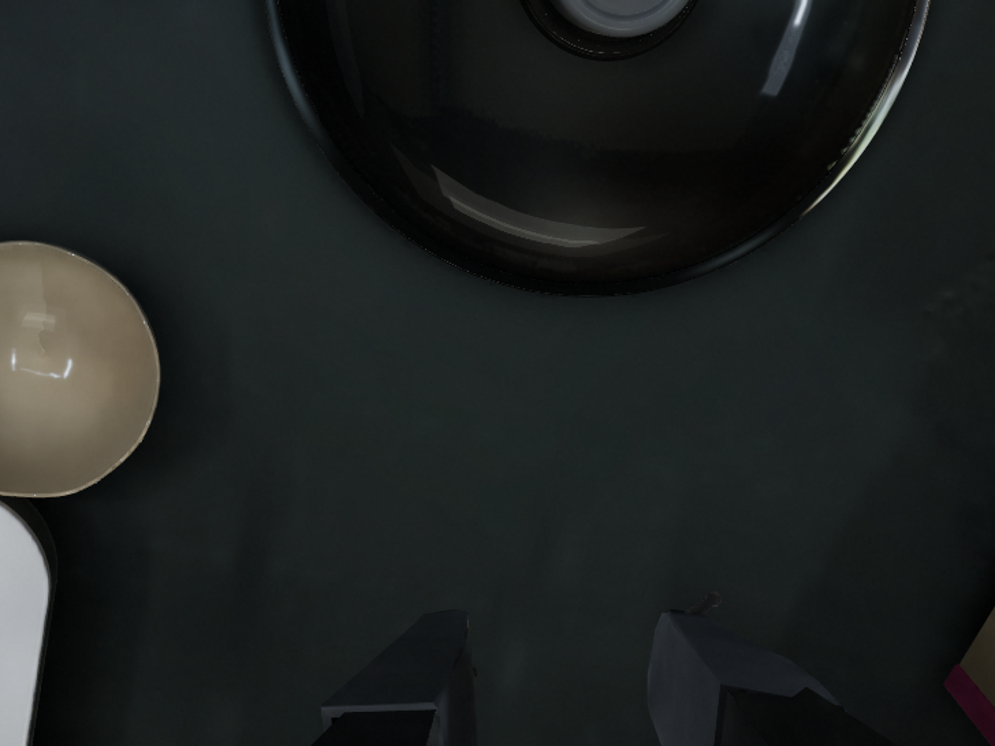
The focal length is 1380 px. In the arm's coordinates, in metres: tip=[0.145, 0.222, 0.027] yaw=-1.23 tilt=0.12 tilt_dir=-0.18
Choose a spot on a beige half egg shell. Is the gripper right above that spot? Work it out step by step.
Beige half egg shell: pixel (67, 335)
Spot straight below the gripper: (491, 394)
Error right in the picture: about -0.082 m
Error up in the picture: about 0.013 m
Picture right, in the arm's axes = (cos(yaw), sin(yaw)) = (cos(-1.23), sin(-1.23)) = (0.334, -0.942)
Picture up, in the arm's axes = (-sin(yaw), cos(yaw)) = (0.942, 0.334)
Move = error right * picture right + error up * picture up = -0.082 * (0.334, -0.942) + 0.013 * (0.942, 0.334) = (-0.015, 0.082) m
New position = tip + move = (0.145, 0.222) + (-0.015, 0.082) = (0.130, 0.304) m
Distance to move = sqrt((-0.015)^2 + 0.082^2) = 0.083 m
Lined up (within 0.02 m)? 0.083 >= 0.02, so no
